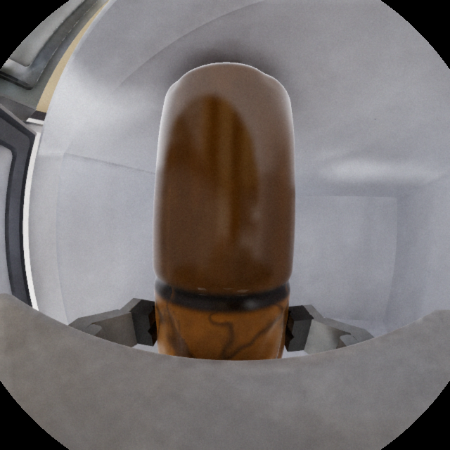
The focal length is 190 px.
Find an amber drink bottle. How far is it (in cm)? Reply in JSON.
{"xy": [223, 153], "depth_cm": 5.1}
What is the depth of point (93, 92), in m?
0.07
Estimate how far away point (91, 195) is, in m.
0.18
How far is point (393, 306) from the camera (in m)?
0.27
